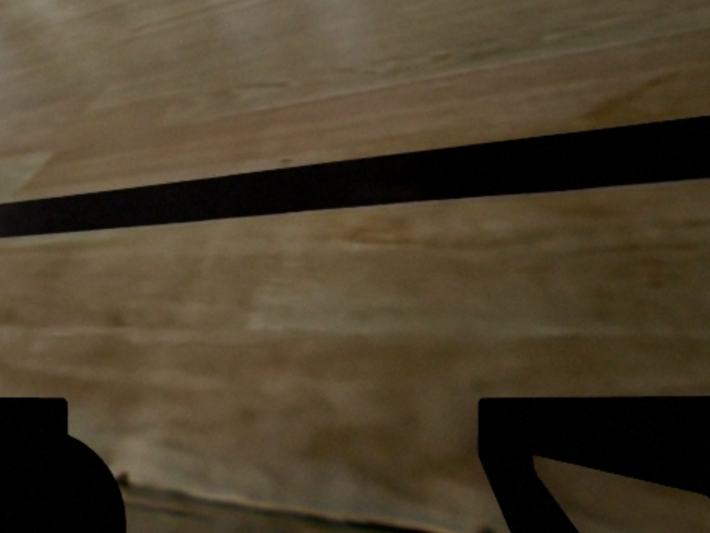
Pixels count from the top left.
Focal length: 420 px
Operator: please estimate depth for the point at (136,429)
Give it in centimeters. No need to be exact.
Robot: It's about 15 cm away.
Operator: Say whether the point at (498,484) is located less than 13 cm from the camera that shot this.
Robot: yes
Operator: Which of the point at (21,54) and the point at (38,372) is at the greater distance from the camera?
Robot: It would be the point at (21,54).
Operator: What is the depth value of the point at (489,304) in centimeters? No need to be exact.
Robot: 16 cm, roughly.
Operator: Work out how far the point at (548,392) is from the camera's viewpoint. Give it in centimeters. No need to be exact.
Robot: 13 cm from the camera.
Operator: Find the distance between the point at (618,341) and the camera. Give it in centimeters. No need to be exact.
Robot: Roughly 14 cm from the viewpoint.
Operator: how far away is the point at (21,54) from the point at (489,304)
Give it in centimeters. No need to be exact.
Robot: It's about 87 cm.
